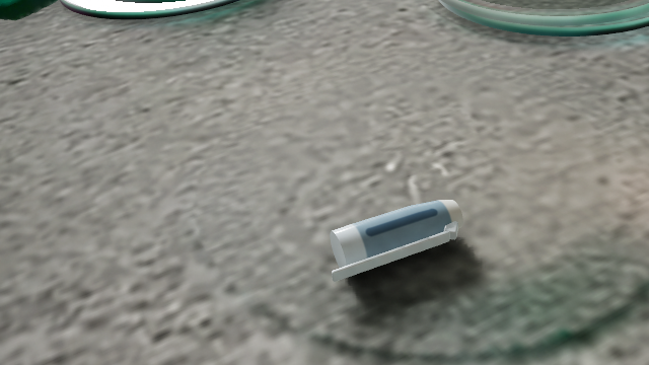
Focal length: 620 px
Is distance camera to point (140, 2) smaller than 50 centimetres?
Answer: Yes.
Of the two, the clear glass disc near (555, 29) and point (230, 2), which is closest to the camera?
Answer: The clear glass disc near (555, 29).
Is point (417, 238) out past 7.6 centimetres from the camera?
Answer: Yes.
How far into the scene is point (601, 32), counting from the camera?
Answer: 26.9 centimetres.
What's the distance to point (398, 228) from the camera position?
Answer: 16.7 centimetres.
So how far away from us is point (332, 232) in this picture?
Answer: 16.9 centimetres.
